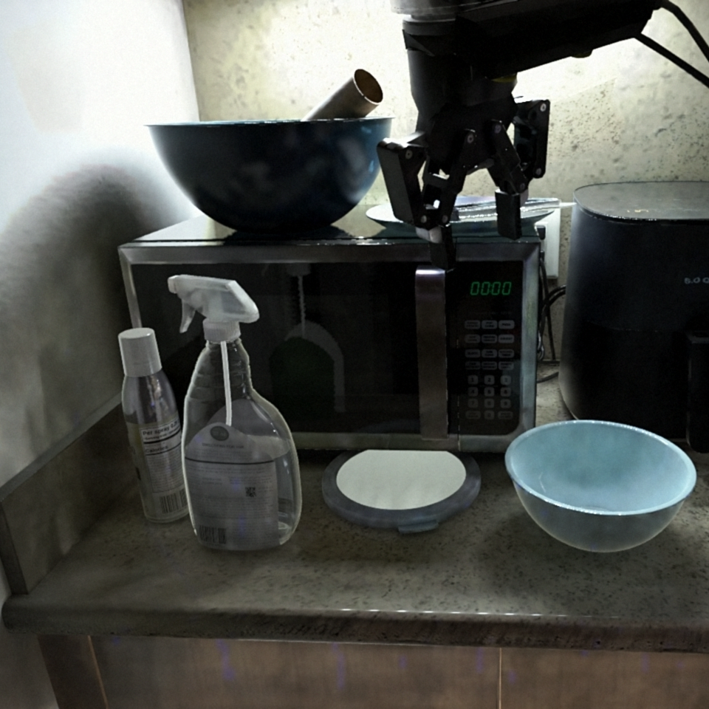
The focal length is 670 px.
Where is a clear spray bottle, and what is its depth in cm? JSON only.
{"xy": [249, 453], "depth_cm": 64.0}
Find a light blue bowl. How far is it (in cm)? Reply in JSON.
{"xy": [617, 501], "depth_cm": 72.1}
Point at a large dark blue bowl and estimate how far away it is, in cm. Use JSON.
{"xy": [280, 197], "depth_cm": 71.9}
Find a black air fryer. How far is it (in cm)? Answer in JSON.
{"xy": [670, 245], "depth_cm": 76.6}
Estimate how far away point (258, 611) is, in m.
0.598
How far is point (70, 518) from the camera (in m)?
0.688
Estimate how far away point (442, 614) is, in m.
0.586
